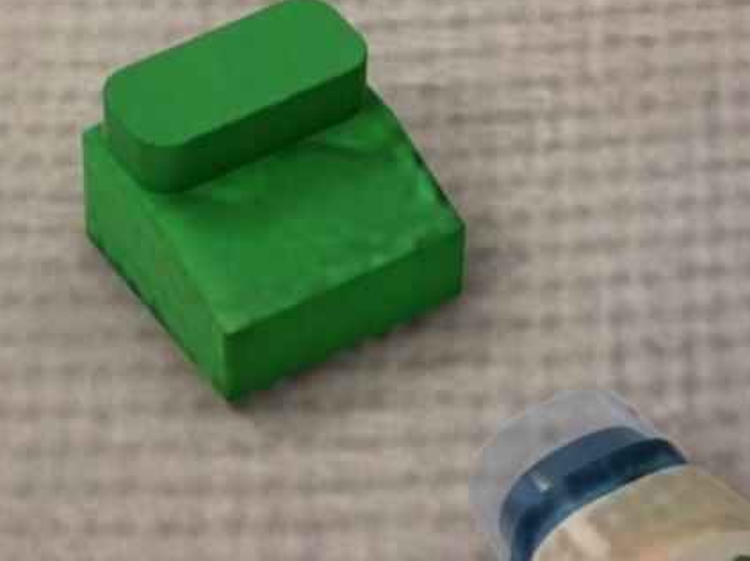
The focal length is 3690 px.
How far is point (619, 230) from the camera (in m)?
0.881
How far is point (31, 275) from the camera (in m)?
0.869
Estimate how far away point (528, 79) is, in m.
0.919
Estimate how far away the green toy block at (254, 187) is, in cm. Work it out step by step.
Physical size ≈ 8.0 cm
Opposite edges: (186, 41), (333, 354)
Size in the image = √((333 − 186)² + (354 − 41)²) = 346 px
Distance from the camera = focal length × physical size ÷ size in the image = 3690 × 8.0 ÷ 346 = 85.3 cm
